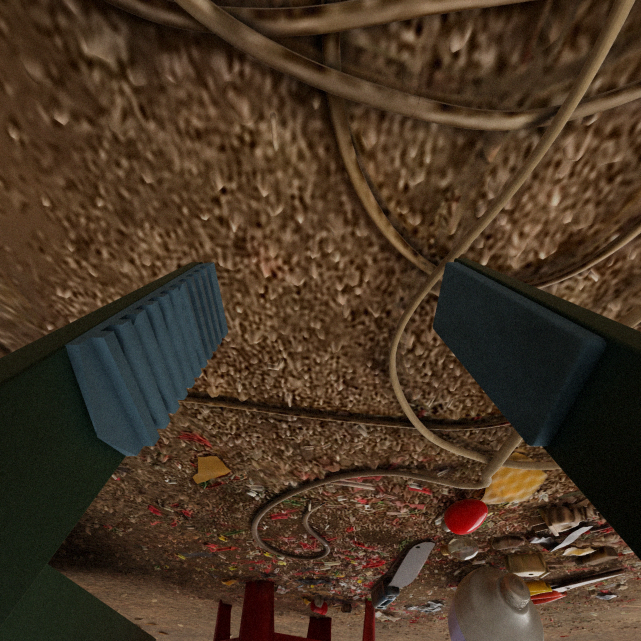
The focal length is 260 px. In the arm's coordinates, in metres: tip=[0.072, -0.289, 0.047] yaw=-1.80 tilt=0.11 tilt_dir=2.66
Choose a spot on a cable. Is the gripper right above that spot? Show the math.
Cable: at (596, 56)
Where the gripper would land: (328, 251)
Offset right in the image: about 0.070 m
Offset up in the image: about 0.060 m
Image right, in the arm's axes = (cos(yaw), sin(yaw)) = (cos(-1.80), sin(-1.80)) = (-0.227, -0.974)
Image up, in the arm's axes = (-sin(yaw), cos(yaw)) = (0.974, -0.227)
Move = offset right * image right + offset up * image up = 0.070 * (-0.227, -0.974) + 0.060 * (0.974, -0.227) = (0.043, -0.082) m
Target = tip + move = (0.072, -0.289) + (0.043, -0.082) = (0.115, -0.371) m
Distance to move = sqrt(0.043^2 + (-0.082)^2) = 0.093 m
Lined up (within 0.02 m)? 0.093 >= 0.02, so no
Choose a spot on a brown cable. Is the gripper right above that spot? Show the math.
Brown cable: at (244, 34)
Where the gripper would land: (328, 251)
Offset right in the image: about -0.023 m
Offset up in the image: about 0.067 m
Image right, in the arm's axes = (cos(yaw), sin(yaw)) = (cos(-1.80), sin(-1.80)) = (-0.227, -0.974)
Image up, in the arm's axes = (-sin(yaw), cos(yaw)) = (0.974, -0.227)
Move = offset right * image right + offset up * image up = -0.023 * (-0.227, -0.974) + 0.067 * (0.974, -0.227) = (0.070, 0.007) m
Target = tip + move = (0.072, -0.289) + (0.070, 0.007) = (0.142, -0.282) m
Distance to move = sqrt(0.070^2 + 0.007^2) = 0.070 m
Lined up (within 0.02 m)? 0.070 >= 0.02, so no
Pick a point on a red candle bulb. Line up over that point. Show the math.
Red candle bulb: at (469, 511)
Where the gripper would land: (328, 251)
Offset right in the image: about 0.127 m
Offset up in the image: about -0.233 m
Image right, in the arm's axes = (cos(yaw), sin(yaw)) = (cos(-1.80), sin(-1.80)) = (-0.227, -0.974)
Image up, in the arm's axes = (-sin(yaw), cos(yaw)) = (0.974, -0.227)
Move = offset right * image right + offset up * image up = 0.127 * (-0.227, -0.974) + (-0.233) * (0.974, -0.227) = (-0.256, -0.071) m
Target = tip + move = (0.072, -0.289) + (-0.256, -0.071) = (-0.184, -0.360) m
Distance to move = sqrt((-0.256)^2 + (-0.071)^2) = 0.266 m
Lined up before moving (within 0.02 m)? 0.266 >= 0.02, so no
